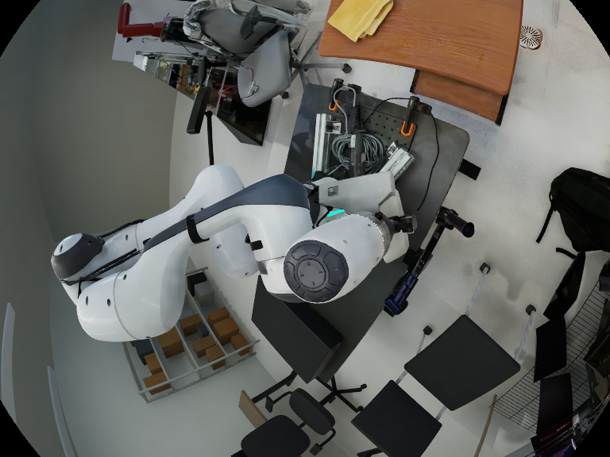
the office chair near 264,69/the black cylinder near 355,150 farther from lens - the office chair
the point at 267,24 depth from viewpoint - 914 mm
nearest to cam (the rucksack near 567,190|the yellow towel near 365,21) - the yellow towel
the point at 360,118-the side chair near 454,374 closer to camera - the point at 360,118
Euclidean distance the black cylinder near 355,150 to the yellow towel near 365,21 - 401 mm
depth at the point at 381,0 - 428 mm
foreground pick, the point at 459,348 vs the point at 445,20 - the point at 445,20
